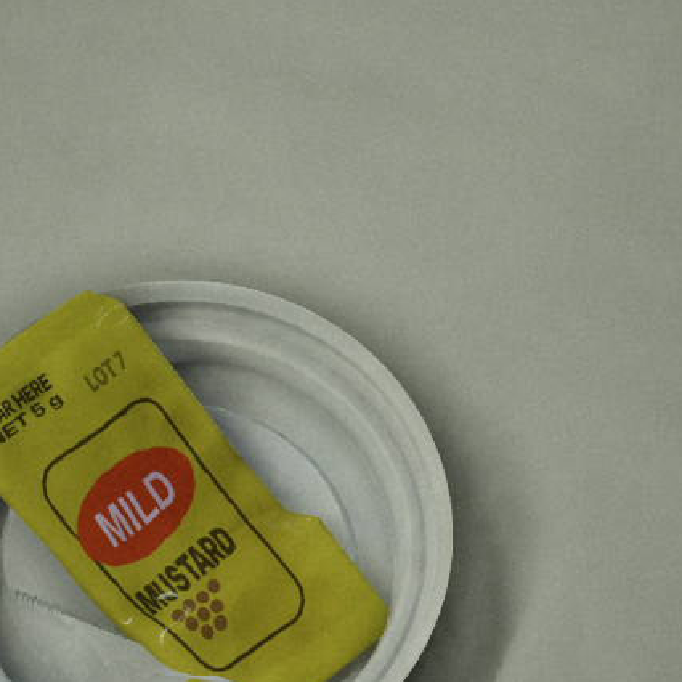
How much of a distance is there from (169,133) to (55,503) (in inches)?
3.08

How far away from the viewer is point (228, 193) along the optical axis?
0.737m

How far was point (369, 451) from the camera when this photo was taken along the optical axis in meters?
0.716

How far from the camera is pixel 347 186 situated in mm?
738

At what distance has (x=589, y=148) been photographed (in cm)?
74.1

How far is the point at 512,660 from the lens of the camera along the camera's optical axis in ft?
2.323

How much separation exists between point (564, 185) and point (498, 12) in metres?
0.036

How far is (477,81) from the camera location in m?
0.745

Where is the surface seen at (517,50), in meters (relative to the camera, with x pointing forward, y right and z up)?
(0.747, 0.032, 0.053)

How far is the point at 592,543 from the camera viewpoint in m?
0.715

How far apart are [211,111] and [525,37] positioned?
0.059 meters

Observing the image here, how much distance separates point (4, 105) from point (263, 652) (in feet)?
0.378

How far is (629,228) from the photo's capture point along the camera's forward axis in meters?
0.736

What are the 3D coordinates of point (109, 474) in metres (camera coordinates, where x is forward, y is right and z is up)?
(0.705, -0.040, -0.023)
